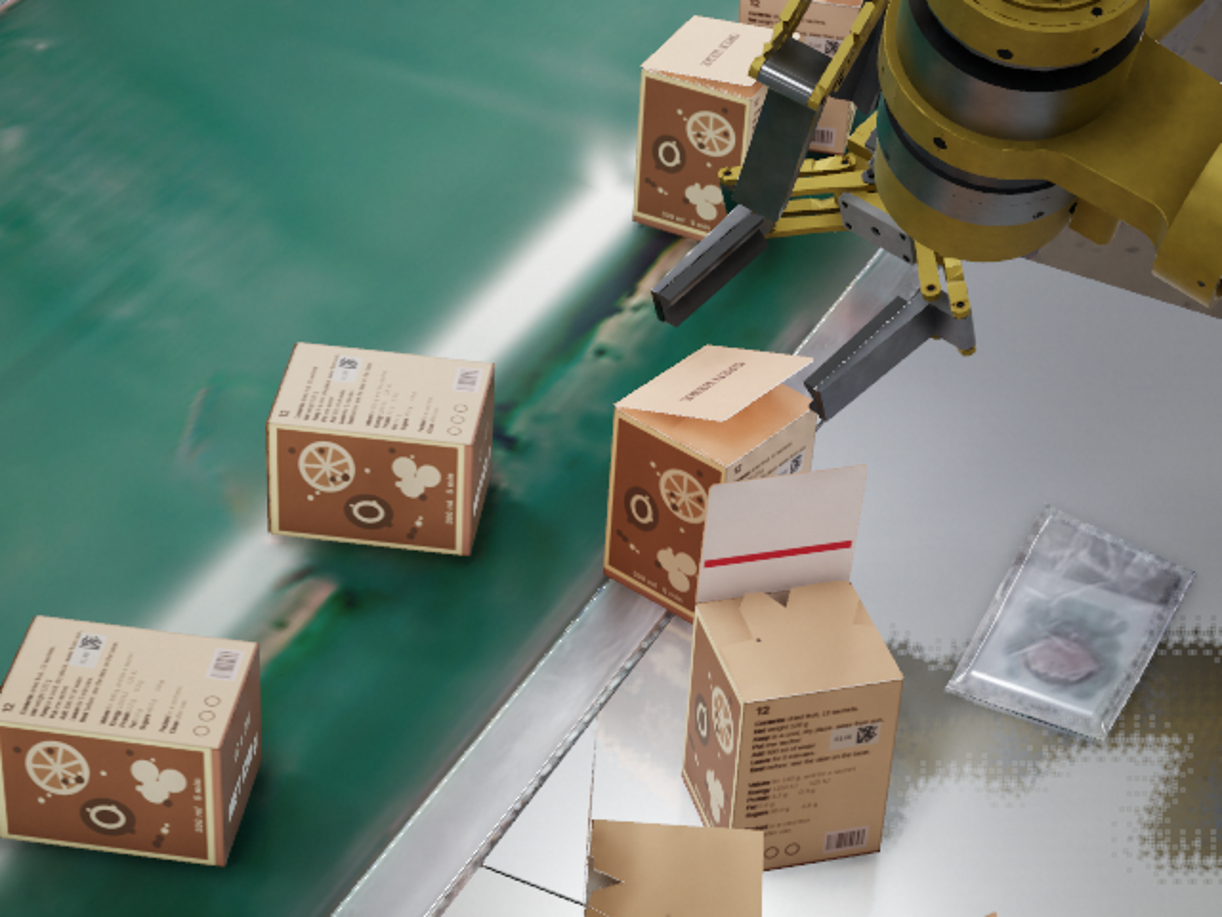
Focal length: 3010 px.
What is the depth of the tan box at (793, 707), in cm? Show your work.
True size ≈ 18.1 cm
Edges: (780, 869), (812, 472)
Apparent size = √((812 − 780)² + (869 − 472)²) = 398 px
Depth = focal length × true size ÷ apparent size = 3010 × 18.1 ÷ 398 = 136.9 cm
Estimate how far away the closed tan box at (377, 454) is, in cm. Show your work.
True size ≈ 10.0 cm
Edges: (368, 544), (389, 351)
Apparent size = √((389 − 368)² + (544 − 351)²) = 194 px
Depth = focal length × true size ÷ apparent size = 3010 × 10.0 ÷ 194 = 155.2 cm
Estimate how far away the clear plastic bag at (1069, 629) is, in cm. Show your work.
True size ≈ 8.6 cm
Edges: (996, 591), (1144, 668)
Apparent size = √((1144 − 996)² + (668 − 591)²) = 167 px
Depth = focal length × true size ÷ apparent size = 3010 × 8.6 ÷ 167 = 155.0 cm
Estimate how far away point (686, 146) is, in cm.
174.5
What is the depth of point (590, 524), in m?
1.551
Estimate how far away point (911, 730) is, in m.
1.433
